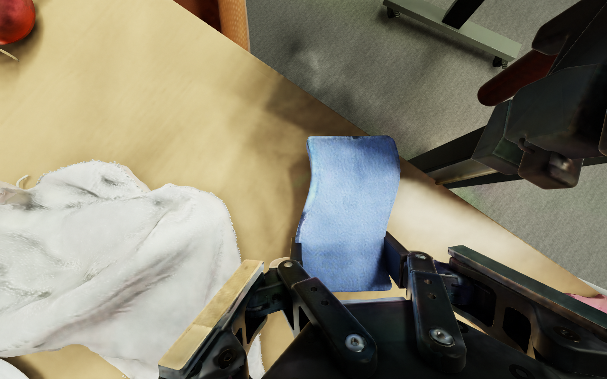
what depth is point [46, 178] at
161 millimetres.

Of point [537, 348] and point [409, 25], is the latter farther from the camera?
Yes.

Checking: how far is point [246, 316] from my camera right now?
111 millimetres.

